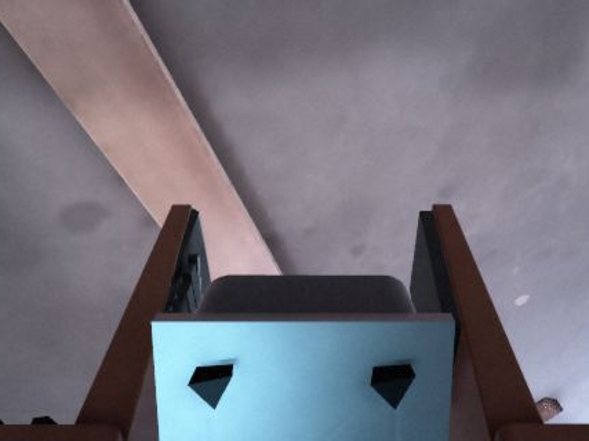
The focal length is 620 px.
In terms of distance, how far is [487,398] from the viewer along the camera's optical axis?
0.318 ft

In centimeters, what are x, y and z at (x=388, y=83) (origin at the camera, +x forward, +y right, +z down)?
(30.6, 4.7, -6.8)

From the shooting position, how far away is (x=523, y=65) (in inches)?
12.83

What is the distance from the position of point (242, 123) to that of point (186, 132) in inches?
1.37

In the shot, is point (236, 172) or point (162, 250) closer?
point (162, 250)

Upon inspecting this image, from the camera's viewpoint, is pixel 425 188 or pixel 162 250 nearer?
pixel 162 250

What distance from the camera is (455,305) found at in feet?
0.38

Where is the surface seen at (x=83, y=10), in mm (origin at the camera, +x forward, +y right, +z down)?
(218, -73, -73)

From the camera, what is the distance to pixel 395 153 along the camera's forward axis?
0.34 metres

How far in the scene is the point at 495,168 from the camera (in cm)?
38.4

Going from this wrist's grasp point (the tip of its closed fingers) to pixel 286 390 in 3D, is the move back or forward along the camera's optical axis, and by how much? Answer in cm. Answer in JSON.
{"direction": "back", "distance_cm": 9.0}

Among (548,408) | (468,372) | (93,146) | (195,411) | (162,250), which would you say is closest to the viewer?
(195,411)

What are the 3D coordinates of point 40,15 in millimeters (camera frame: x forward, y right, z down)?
(215, -87, -70)

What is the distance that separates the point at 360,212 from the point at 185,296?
0.26 metres

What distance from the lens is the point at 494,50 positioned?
31.2 cm

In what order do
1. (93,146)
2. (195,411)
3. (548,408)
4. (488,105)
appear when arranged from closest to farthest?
(195,411)
(93,146)
(488,105)
(548,408)

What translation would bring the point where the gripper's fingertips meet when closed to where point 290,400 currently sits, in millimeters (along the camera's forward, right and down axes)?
(-90, -5, 9)

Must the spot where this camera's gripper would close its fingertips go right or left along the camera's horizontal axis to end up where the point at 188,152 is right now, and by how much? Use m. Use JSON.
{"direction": "left", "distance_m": 0.052}

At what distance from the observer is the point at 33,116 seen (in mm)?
259

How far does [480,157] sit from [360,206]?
79mm

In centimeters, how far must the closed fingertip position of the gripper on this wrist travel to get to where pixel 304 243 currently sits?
23.1

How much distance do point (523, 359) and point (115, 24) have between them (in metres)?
0.56

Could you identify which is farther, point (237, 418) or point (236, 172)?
point (236, 172)

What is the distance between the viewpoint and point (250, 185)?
327 millimetres

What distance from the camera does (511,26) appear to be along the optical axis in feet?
1.00

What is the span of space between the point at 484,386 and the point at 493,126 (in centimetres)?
28.1

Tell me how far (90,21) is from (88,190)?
9.8 cm
